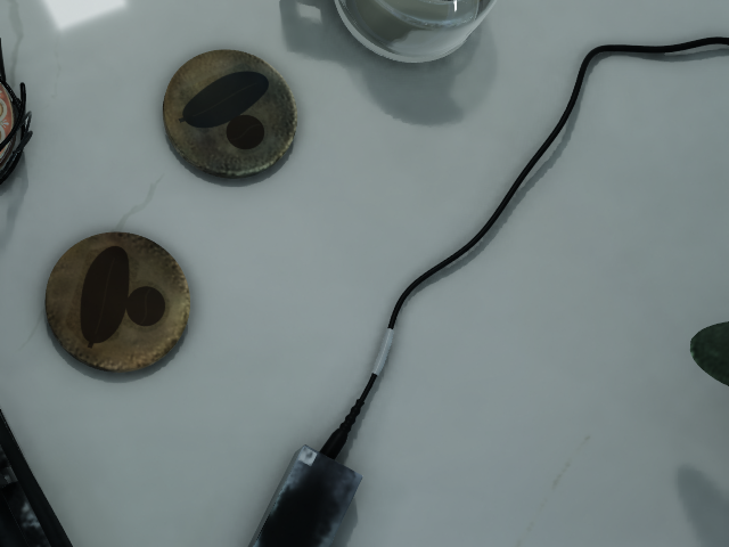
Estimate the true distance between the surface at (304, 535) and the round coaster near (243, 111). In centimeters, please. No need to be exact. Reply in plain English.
Measured in 3D, the distance from the surface at (304, 535) to the round coaster near (243, 111) is 32 centimeters.
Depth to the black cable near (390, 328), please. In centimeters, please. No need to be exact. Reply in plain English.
The scene depth at the black cable near (390, 328) is 101 centimeters.
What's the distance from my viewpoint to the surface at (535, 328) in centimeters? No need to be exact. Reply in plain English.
The camera is separated from the surface at (535, 328) by 105 centimeters.
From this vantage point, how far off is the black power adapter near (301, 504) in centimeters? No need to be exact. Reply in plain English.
The picture puts the black power adapter near (301, 504) at a depth of 93 centimeters.
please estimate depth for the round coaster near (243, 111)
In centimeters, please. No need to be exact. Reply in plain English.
Relative to the camera, the round coaster near (243, 111) sits at a depth of 103 centimeters.
